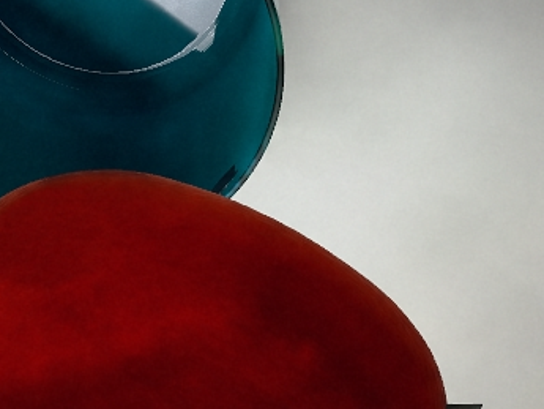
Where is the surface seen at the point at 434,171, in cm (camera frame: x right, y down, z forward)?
(5.9, -1.2, 32.1)

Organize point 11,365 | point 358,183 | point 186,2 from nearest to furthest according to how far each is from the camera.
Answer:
1. point 11,365
2. point 186,2
3. point 358,183

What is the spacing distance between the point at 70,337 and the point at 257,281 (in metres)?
0.023

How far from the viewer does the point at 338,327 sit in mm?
107

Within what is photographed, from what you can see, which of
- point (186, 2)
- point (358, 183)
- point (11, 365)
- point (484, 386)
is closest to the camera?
point (11, 365)

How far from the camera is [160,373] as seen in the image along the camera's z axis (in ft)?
0.322

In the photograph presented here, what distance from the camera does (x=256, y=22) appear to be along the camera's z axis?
26.8cm

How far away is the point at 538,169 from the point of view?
0.321 meters

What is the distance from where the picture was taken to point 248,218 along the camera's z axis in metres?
0.115

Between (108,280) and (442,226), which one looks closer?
(108,280)

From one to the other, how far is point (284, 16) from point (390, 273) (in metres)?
0.119

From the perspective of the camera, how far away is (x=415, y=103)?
0.999 feet

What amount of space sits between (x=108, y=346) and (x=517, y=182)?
0.826 feet

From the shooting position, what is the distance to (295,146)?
12.39 inches

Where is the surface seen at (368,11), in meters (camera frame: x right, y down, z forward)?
(0.031, -0.062, 0.285)

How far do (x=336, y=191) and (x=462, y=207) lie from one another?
48 mm

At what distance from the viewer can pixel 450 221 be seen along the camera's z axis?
13.19 inches

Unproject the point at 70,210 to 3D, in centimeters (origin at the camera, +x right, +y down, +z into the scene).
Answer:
(-2.6, 0.1, 11.3)

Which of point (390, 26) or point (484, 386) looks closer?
point (390, 26)

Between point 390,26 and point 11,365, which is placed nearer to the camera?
point 11,365

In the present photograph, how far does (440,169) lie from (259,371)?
0.761 feet

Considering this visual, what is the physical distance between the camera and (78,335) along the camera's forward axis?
100mm

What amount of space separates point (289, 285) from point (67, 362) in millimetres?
28
